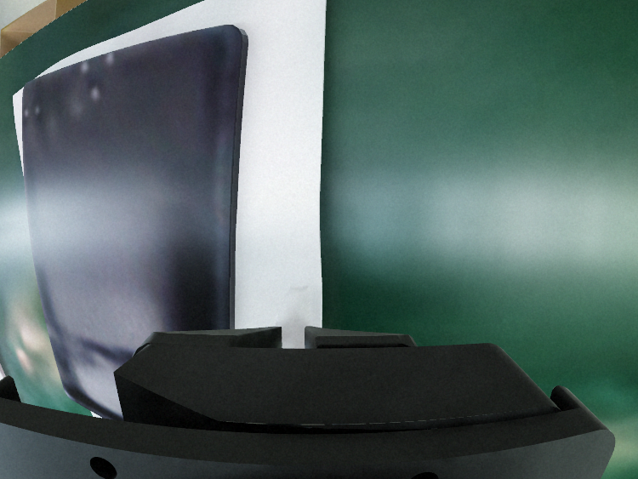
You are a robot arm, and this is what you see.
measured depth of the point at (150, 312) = 17.2 centimeters
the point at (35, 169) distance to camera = 17.9 centimeters
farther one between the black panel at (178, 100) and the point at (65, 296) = the point at (65, 296)
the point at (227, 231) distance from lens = 14.5 centimeters
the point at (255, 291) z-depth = 15.3 centimeters
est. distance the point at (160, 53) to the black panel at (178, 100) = 2.3 centimeters
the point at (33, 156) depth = 17.7 centimeters
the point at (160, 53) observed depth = 13.5 centimeters
